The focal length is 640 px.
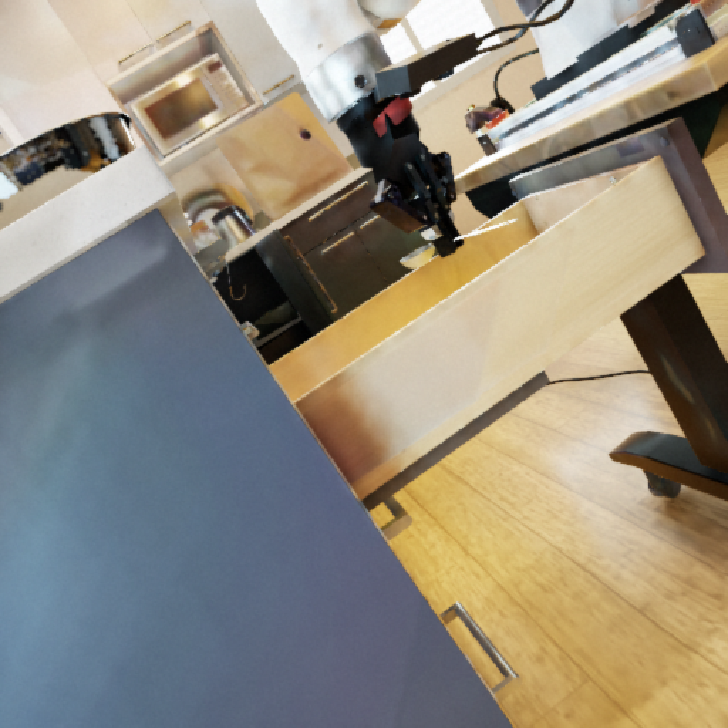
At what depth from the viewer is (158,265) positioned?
460 millimetres

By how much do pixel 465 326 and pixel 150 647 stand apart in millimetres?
363

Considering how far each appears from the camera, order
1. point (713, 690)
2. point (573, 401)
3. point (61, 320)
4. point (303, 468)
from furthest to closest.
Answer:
1. point (573, 401)
2. point (713, 690)
3. point (303, 468)
4. point (61, 320)

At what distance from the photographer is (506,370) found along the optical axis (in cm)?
58.3

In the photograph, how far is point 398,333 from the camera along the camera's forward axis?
21.93 inches

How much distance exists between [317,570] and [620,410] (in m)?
1.345

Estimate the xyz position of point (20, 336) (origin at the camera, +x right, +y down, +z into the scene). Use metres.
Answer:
(-0.237, -0.019, 0.445)

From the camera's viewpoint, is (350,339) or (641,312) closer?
(350,339)

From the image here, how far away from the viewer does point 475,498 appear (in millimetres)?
1685

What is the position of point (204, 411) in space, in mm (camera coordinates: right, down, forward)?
(-119, 35, 479)

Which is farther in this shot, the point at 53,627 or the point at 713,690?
the point at 713,690

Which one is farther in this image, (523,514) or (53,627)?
(523,514)

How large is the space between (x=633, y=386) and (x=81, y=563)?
1.572 metres

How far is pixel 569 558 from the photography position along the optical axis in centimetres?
127.8

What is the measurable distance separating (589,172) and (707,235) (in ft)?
0.502

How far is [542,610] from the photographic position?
1193 mm

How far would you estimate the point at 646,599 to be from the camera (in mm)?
1081

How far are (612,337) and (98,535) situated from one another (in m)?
1.911

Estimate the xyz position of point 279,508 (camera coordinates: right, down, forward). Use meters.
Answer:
(-0.066, 0.112, 0.500)

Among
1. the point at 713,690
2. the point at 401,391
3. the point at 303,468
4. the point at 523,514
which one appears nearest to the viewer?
the point at 303,468

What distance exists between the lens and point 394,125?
642mm

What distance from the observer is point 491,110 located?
3.554 feet

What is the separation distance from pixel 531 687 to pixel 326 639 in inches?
27.07
